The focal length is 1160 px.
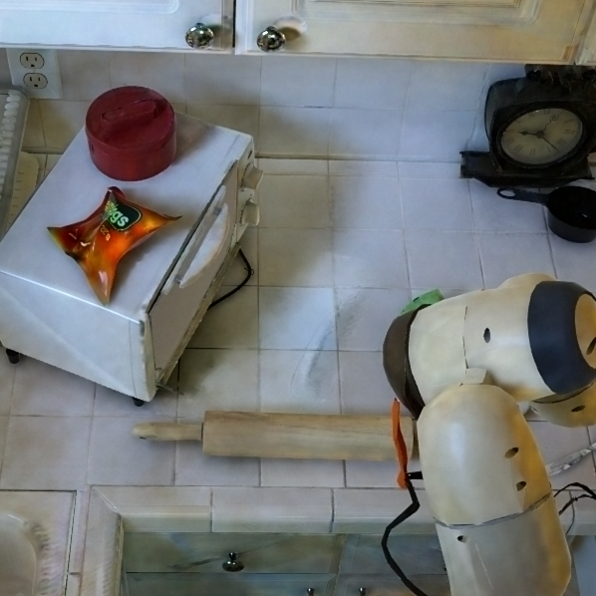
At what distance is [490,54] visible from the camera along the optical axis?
1285mm

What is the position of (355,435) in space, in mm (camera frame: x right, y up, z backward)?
(74, -176, -1490)

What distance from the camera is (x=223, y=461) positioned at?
1518mm

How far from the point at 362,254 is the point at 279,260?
0.412 ft

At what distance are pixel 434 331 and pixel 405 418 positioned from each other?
1.476 feet

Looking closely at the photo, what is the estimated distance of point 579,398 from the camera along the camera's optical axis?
1.177 meters

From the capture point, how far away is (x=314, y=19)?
124.0 centimetres

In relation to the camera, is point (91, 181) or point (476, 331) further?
point (91, 181)

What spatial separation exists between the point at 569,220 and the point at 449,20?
0.641 metres

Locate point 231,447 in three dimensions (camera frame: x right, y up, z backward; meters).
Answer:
(-0.085, -0.193, -1.486)

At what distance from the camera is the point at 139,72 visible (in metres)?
1.705

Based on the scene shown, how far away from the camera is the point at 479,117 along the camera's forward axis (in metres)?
1.793

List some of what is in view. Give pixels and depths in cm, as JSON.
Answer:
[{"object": "rolling pin", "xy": [355, 433], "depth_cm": 149.0}, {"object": "snack bag", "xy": [114, 229], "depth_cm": 141.0}, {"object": "black cup", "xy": [580, 205], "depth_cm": 180.8}, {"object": "black clock", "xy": [545, 122], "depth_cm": 172.7}, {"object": "red container", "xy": [149, 125], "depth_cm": 151.7}]

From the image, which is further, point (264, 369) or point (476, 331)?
point (264, 369)

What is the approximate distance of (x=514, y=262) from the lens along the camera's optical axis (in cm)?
175.2

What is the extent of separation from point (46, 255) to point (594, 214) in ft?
2.807

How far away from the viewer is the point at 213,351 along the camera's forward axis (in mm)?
1621

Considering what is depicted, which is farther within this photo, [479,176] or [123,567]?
[479,176]
